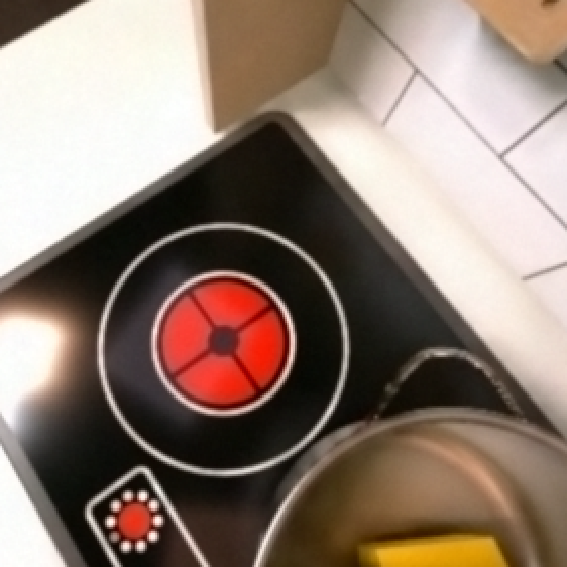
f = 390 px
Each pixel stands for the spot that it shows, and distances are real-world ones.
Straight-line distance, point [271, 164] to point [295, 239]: 0.039 metres.
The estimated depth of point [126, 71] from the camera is 0.196 metres.
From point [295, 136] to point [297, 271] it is 0.069 metres.
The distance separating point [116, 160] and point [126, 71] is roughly 0.051 metres.
